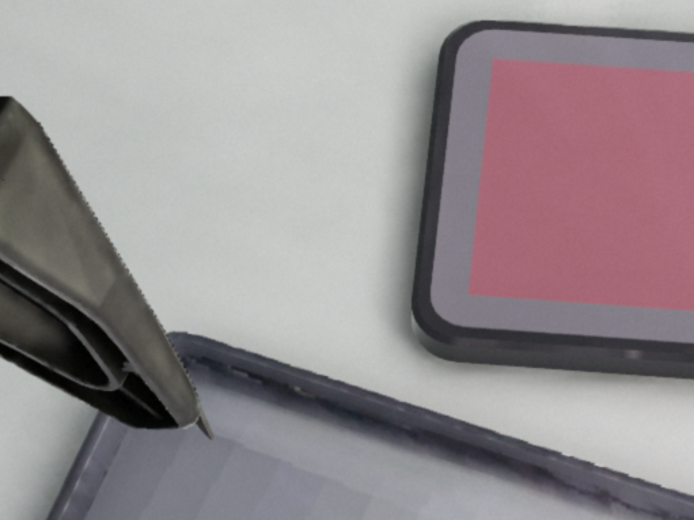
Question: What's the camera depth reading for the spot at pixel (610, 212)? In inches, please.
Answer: Roughly 34.6 in

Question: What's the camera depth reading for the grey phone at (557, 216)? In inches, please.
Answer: Roughly 34.6 in

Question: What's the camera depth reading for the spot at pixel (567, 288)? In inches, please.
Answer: Roughly 34.3 in

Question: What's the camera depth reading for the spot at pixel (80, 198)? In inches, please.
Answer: Roughly 29.0 in

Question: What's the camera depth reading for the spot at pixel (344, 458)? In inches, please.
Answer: Roughly 34.0 in

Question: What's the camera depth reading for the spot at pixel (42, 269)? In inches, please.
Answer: Roughly 28.9 in

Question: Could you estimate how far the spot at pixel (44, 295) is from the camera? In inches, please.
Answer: Roughly 29.4 in

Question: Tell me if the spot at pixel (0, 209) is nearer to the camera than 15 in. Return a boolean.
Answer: False

